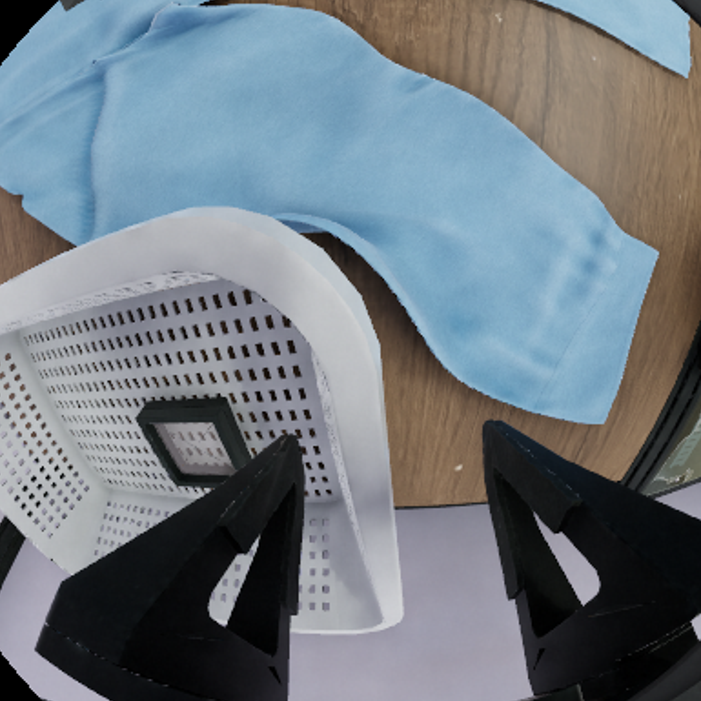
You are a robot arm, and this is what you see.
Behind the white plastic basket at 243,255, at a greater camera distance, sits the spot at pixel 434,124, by 7 cm.
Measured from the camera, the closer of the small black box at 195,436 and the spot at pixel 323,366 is the spot at pixel 323,366.
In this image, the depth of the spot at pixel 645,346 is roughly 18 cm.
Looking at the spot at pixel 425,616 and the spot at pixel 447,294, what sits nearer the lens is the spot at pixel 447,294.
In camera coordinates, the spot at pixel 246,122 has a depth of 14 cm.
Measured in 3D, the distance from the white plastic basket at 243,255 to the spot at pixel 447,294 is 13 cm.
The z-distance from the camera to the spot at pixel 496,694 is 15 cm.
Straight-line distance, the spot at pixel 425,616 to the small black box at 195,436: 24 cm.
